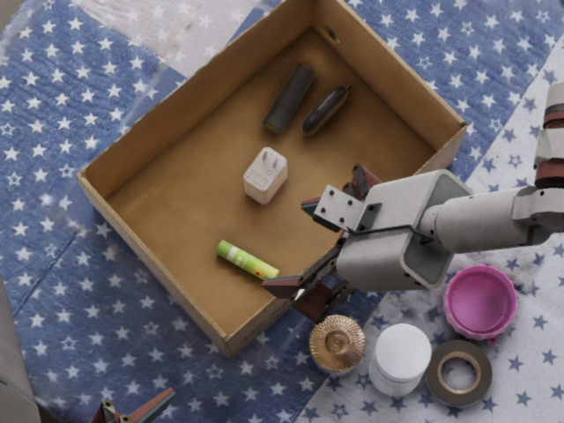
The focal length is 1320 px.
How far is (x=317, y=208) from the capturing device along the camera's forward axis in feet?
3.30

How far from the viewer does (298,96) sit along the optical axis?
130.3cm

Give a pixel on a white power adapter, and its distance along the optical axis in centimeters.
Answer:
[257,181], 125.1 centimeters

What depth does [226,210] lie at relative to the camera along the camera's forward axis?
1291 mm

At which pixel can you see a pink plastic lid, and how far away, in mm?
[469,304], 1263 mm

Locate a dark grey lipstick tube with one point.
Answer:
(304, 78)

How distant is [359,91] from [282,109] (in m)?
0.09

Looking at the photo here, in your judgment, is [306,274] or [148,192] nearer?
[306,274]

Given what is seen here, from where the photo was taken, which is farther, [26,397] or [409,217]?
[26,397]

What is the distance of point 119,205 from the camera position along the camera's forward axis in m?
1.29

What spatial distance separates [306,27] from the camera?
1.34 m

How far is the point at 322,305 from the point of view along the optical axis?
1.05 m

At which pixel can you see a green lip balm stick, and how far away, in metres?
[244,257], 1.262 metres

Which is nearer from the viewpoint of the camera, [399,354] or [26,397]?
[399,354]

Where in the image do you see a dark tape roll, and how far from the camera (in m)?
(435, 388), 1.230 m

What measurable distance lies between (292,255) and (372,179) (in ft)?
0.69

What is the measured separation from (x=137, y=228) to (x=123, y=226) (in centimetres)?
10.8

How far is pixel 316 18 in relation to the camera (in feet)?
4.32

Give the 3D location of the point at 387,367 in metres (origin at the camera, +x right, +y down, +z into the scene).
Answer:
(0.091, 0.136, 1.147)

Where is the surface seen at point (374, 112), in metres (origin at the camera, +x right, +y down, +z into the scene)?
(0.093, -0.099, 1.317)

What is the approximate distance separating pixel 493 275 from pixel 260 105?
285 mm

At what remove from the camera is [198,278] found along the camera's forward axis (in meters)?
1.27
